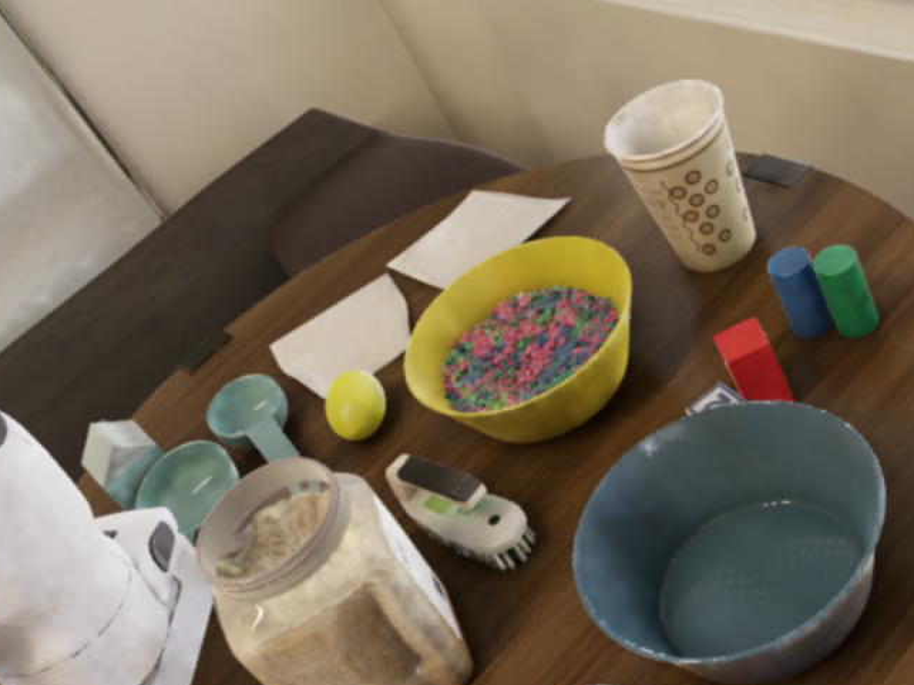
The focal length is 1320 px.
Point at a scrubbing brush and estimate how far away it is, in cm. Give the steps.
Location: (446, 517)
Endpoints: (389, 467), (522, 552)
Size in the image = √((522 - 389)² + (552 - 467)²) = 158 px
Actual size ≈ 10.4 cm
Depth = focal length × actual size / size in the image = 1320 × 10.4 / 158 = 86.9 cm
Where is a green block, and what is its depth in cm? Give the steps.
Location: (834, 285)
Endpoints: (830, 247), (863, 336)
Size in the image = √((863 - 830)² + (336 - 247)²) = 95 px
Actual size ≈ 6.4 cm
Depth = focal length × actual size / size in the image = 1320 × 6.4 / 95 = 88.9 cm
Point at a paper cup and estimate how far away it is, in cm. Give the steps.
Location: (705, 197)
Endpoints: (655, 87), (700, 271)
Size in the image = √((700 - 655)² + (271 - 87)²) = 189 px
Actual size ≈ 14.2 cm
Depth = focal length × actual size / size in the image = 1320 × 14.2 / 189 = 99.2 cm
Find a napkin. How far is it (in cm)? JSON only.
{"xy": [461, 232], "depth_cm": 116.6}
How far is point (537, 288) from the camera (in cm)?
100.0
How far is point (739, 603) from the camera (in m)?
0.749
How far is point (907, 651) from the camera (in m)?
0.686
